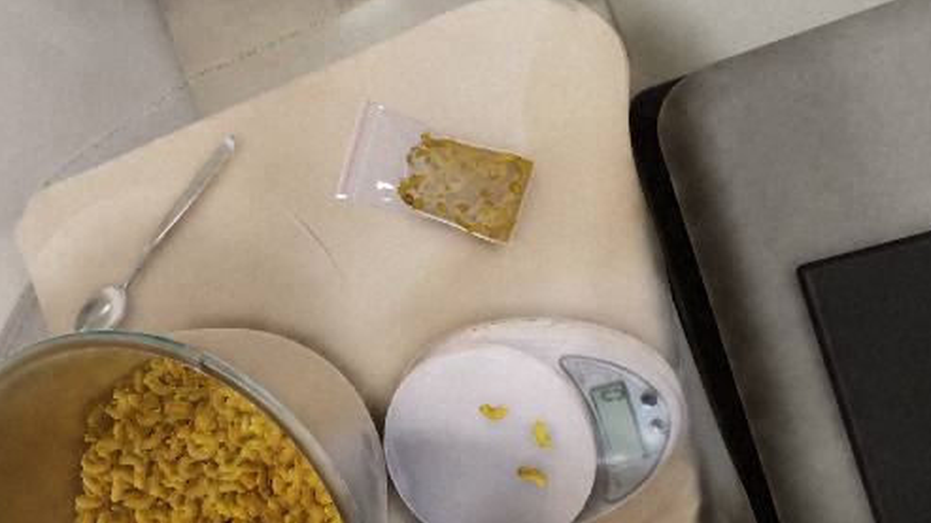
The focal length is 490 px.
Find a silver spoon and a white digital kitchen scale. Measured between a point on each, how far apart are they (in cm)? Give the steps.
Silver spoon: at (95, 310), depth ~ 32.2 cm
White digital kitchen scale: at (459, 476), depth ~ 25.7 cm
Offset in the image plane ~ 24.8 cm
Depth offset = 32.2 - 25.7 = 6.5 cm
Distance = sqrt(offset in the image plane**2 + depth offset**2) = sqrt(24.8**2 + 6.5**2) = 25.6 cm
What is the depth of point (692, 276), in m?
0.395
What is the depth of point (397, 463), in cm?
26.3
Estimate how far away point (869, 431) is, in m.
0.290
